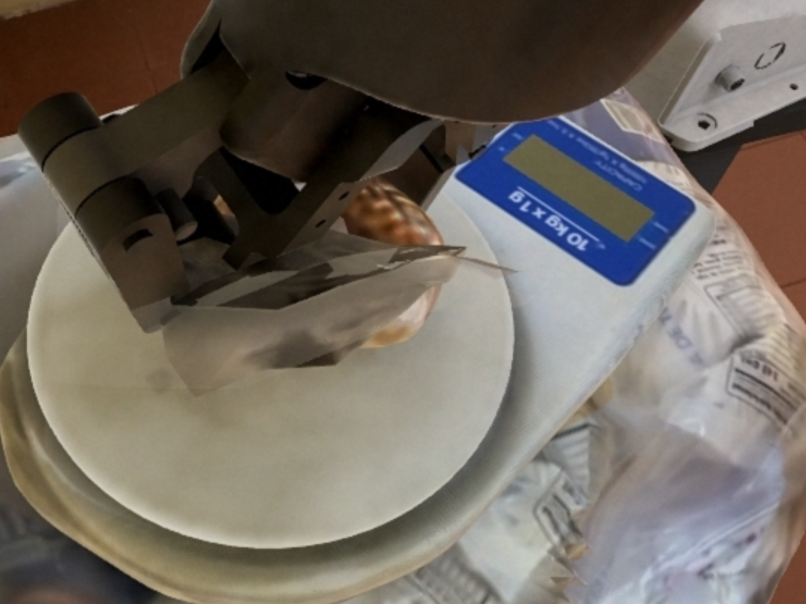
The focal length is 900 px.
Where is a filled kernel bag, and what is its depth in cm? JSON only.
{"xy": [192, 373], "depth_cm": 14.6}
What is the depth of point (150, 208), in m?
0.134
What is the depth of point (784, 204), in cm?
154.5
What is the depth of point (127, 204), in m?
0.133
